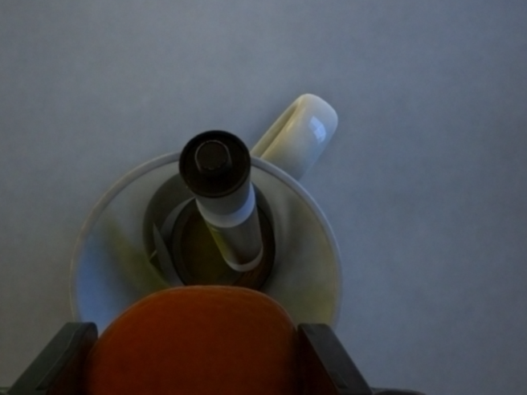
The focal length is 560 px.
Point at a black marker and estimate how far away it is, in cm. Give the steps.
Pixel: (225, 231)
Edges: (213, 237), (259, 222)
Size in the image = sqrt((259 - 213)**2 + (237 - 222)**2) = 48 px
Actual size ~ 1.6 cm
Distance = focal length * actual size / size in the image = 560 * 1.6 / 48 = 18.7 cm
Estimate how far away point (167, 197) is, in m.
0.27
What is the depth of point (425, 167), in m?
0.28
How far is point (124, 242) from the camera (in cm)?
22.6
